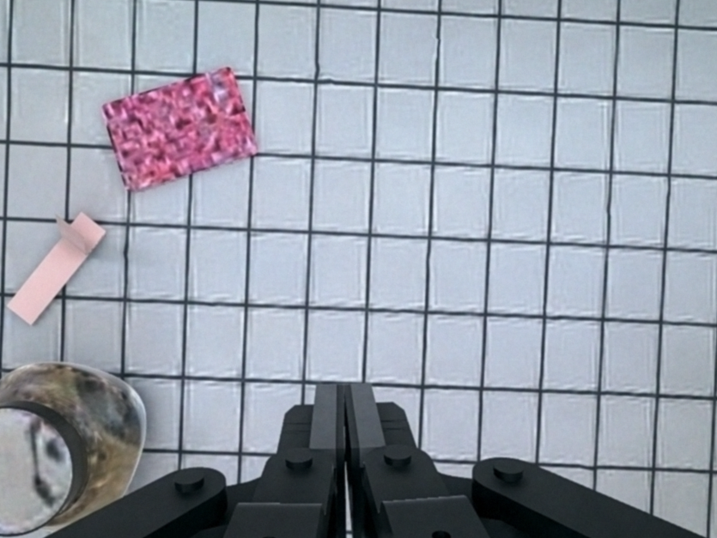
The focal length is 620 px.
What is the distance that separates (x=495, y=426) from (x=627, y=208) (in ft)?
0.535

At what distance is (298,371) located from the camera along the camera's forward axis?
0.390m

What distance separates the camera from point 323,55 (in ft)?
1.277

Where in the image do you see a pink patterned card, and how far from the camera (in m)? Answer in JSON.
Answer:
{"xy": [169, 122], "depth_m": 0.381}

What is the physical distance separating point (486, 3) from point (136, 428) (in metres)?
0.332

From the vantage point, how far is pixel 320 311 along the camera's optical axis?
0.390 m

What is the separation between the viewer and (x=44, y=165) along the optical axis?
0.380m

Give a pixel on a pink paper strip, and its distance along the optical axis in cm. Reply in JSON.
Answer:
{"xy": [39, 298], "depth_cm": 37.7}

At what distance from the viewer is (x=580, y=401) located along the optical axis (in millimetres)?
402

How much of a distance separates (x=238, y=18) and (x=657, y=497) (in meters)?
0.405

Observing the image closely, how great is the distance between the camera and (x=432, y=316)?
395 mm

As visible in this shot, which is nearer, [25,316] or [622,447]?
[25,316]

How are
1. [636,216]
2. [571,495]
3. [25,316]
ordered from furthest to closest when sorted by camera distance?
1. [636,216]
2. [25,316]
3. [571,495]

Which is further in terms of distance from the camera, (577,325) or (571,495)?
(577,325)

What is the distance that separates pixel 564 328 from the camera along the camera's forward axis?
0.401m

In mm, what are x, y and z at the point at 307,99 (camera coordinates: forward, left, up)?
(388, 32, 106)

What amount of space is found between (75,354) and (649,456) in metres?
0.370

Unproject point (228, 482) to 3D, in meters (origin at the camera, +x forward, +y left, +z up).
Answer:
(0.389, 0.082, -0.135)

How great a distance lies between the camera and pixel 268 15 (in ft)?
1.268
